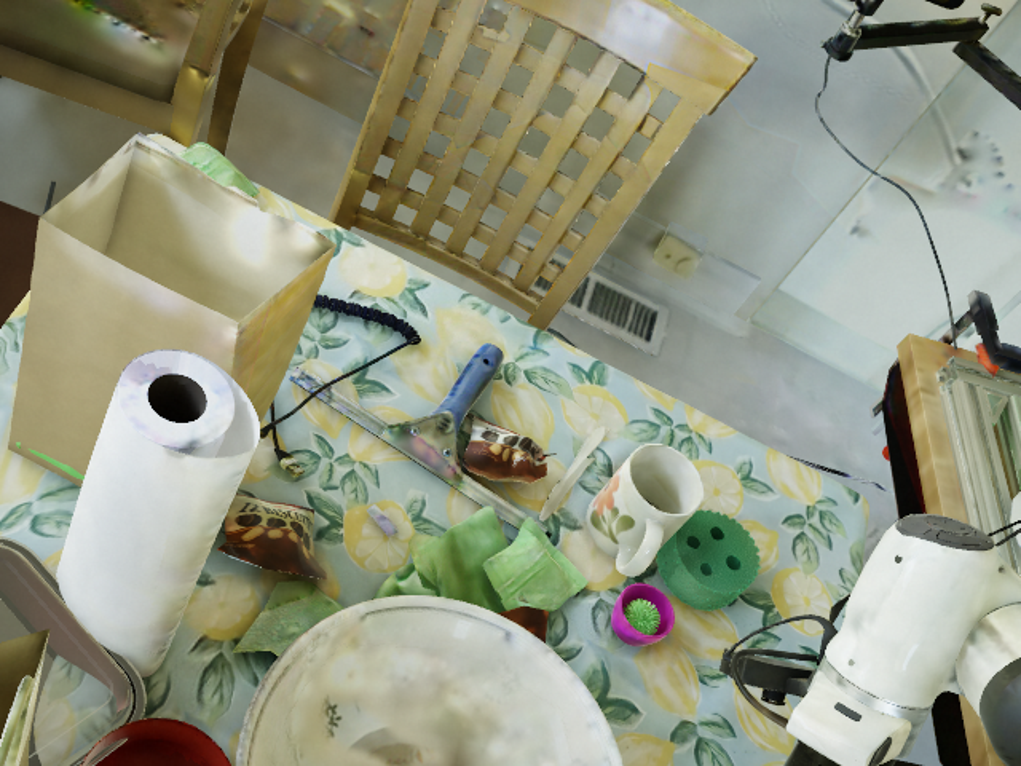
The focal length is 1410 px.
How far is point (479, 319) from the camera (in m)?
1.530
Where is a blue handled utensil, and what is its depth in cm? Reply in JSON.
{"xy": [436, 449], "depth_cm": 138.4}
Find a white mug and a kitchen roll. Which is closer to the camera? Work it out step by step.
White mug: pixel (672, 493), depth ≈ 142.5 cm
Kitchen roll: pixel (168, 522), depth ≈ 101.6 cm
Compare the depths: 101.6 < 142.5
Answer: kitchen roll
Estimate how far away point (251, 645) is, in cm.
118.9
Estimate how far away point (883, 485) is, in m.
2.718
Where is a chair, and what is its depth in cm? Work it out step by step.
Pixel: (650, 24)
Edges: (389, 54), (650, 188)
Apparent span = √((650 − 389)² + (188 − 54)²) = 293 px
True span ≈ 36.4 cm
Distance from the camera = focal length × true span / apparent span = 1410 × 36.4 / 293 = 175.2 cm
